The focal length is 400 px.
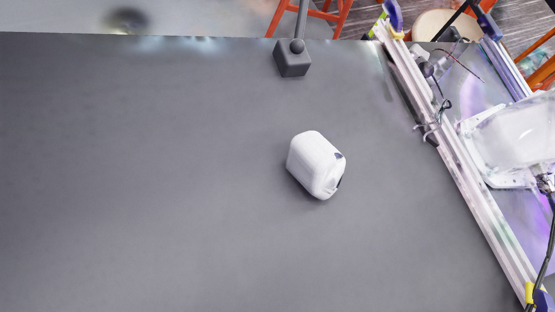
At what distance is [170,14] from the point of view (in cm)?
175.4

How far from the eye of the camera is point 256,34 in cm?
184.6

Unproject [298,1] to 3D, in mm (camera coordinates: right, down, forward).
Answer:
(105, -780, 2036)

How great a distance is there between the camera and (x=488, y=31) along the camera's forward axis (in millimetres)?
913

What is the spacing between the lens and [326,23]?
79.50 inches

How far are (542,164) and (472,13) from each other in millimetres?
1593

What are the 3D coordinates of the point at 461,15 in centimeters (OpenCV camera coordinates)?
(55.7, -42.6, 122.3)

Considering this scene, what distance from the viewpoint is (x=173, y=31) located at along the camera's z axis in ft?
5.63

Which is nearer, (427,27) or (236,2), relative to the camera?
(427,27)

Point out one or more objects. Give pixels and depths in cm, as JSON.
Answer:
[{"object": "white rounded cylinder", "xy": [319, 163], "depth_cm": 56.1}]

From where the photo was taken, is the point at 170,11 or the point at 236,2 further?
the point at 236,2

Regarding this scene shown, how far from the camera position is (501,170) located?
2.333 feet

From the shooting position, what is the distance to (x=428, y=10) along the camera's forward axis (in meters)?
1.19

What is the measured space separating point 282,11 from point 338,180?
1245 millimetres

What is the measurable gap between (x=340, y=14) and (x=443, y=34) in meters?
0.74

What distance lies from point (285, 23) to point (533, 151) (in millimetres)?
1454

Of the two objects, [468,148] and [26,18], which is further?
[26,18]

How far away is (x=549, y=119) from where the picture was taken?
681 mm
